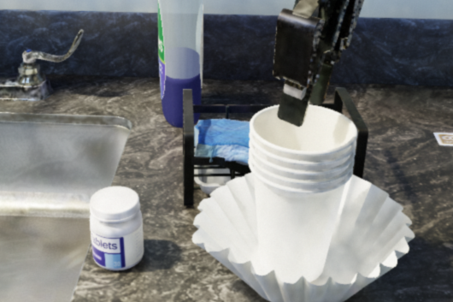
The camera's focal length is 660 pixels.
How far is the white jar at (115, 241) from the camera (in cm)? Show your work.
True size ≈ 4.8 cm
Edge pixels: (91, 243), (143, 239)
Size in the image = √((143 − 91)² + (243 − 239)²) = 52 px
Distance from the camera = focal length × true size / size in the image = 660 × 4.8 / 52 = 60.9 cm
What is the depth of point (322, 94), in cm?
54.2
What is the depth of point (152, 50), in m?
0.992
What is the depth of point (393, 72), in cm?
97.8
